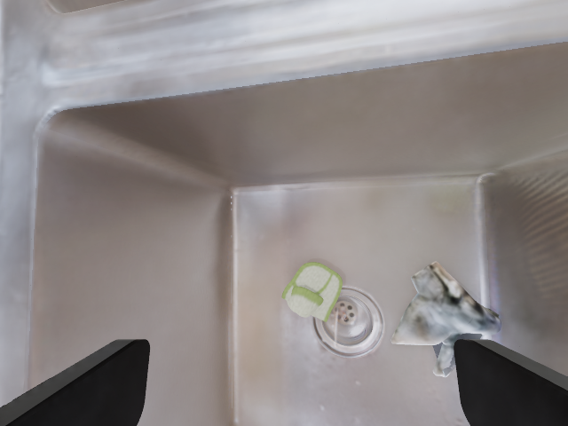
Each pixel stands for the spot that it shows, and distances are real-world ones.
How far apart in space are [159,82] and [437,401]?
494 mm

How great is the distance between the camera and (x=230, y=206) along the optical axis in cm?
31.8

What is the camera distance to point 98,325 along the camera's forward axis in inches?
4.91

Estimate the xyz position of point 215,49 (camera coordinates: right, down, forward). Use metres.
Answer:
(-0.033, -0.080, 0.087)

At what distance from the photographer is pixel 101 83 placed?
9.4cm

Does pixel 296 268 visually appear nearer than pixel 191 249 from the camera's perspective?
No

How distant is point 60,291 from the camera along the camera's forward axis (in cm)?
10.7

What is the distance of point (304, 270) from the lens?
29.2cm

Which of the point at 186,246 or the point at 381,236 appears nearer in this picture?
the point at 186,246

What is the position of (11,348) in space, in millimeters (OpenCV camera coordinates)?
(-146, 72, 96)

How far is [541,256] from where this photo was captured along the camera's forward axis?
20.1 centimetres

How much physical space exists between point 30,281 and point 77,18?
145 millimetres

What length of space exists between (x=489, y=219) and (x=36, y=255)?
1.503 feet

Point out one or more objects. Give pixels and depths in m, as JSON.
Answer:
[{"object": "green white scrap", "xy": [317, 295], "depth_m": 0.282}, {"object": "grey cloth", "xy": [437, 295], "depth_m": 0.264}]

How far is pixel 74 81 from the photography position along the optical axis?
0.097 m

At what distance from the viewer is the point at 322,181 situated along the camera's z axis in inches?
11.50

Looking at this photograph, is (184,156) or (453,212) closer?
(184,156)

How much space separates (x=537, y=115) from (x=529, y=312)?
0.805ft
